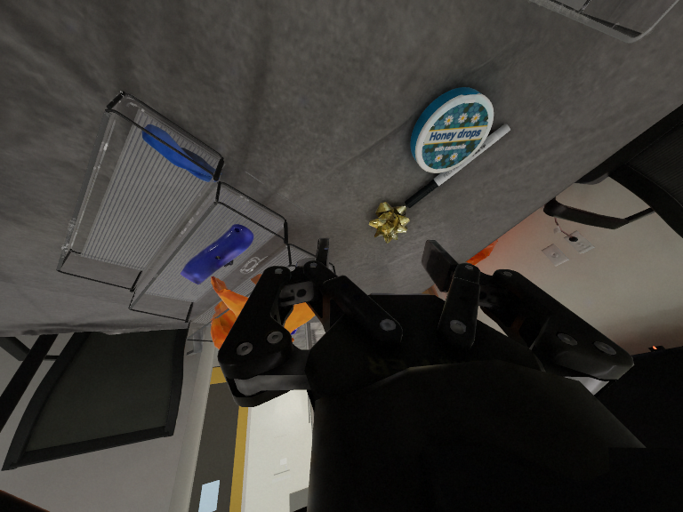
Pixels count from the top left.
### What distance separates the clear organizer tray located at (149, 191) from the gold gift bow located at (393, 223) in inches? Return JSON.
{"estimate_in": 11.6}

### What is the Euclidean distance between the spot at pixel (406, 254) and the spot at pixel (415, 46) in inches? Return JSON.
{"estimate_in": 12.2}

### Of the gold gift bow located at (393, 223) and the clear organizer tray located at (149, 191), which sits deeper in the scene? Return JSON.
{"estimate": "gold gift bow"}

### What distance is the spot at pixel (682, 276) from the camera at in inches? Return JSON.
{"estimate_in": 34.2}

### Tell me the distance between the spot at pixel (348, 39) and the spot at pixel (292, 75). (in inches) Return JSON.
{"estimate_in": 2.0}

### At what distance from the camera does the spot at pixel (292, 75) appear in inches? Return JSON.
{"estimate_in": 6.7}

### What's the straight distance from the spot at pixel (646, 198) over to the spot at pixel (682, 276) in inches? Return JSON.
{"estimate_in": 23.0}

